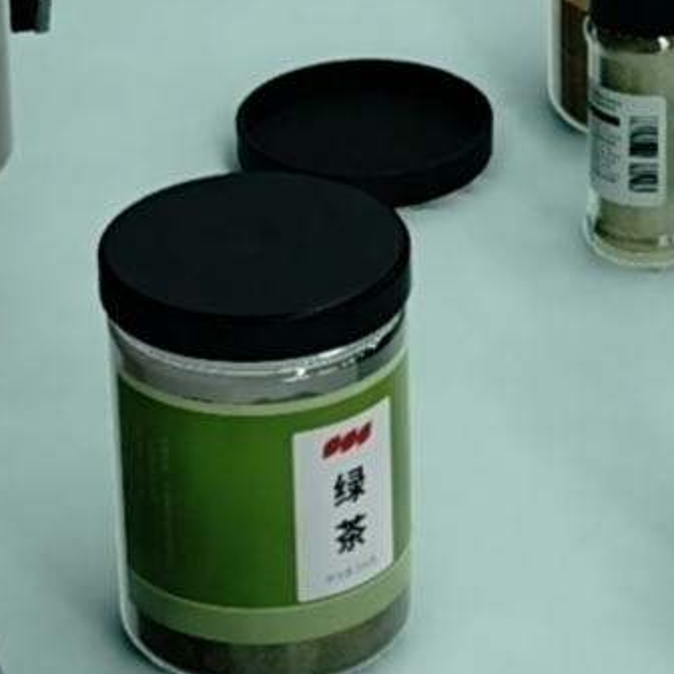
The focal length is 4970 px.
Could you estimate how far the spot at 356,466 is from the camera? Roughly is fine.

From where the picture was taken, the spot at 356,466 is about 135cm away.

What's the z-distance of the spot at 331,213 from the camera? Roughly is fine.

The distance from the camera to the spot at 331,213 is 136cm.

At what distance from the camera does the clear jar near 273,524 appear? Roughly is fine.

The camera sees the clear jar near 273,524 at a depth of 135cm.

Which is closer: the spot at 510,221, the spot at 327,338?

Of the two, the spot at 510,221 and the spot at 327,338, the one nearest the camera is the spot at 327,338.

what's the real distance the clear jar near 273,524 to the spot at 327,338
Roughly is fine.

The real-world distance between the clear jar near 273,524 and the spot at 327,338 is approximately 6cm.

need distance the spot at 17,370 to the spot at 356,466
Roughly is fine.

A string stretched from the spot at 17,370 to the spot at 356,466 would measure 22cm.

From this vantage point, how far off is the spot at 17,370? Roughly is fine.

The distance from the camera to the spot at 17,370 is 154cm.

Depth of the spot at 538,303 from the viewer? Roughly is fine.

From the viewpoint of this photo, the spot at 538,303 is 157cm away.

